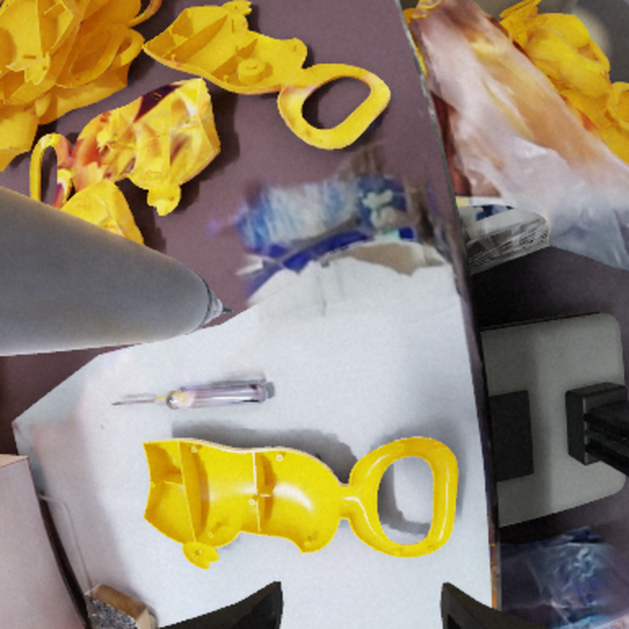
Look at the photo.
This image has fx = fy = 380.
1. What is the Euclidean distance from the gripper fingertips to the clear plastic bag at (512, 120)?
362 mm.
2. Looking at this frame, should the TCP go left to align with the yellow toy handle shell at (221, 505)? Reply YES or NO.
YES.
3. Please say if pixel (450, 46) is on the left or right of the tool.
Right.
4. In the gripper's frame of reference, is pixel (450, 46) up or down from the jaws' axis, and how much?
Up by 396 mm.
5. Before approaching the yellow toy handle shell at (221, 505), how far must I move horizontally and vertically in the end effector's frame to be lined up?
Left by 106 mm, down by 18 mm.
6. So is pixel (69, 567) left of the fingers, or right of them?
Left.
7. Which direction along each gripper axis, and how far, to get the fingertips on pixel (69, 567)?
Left by 311 mm, down by 132 mm, forward by 125 mm.
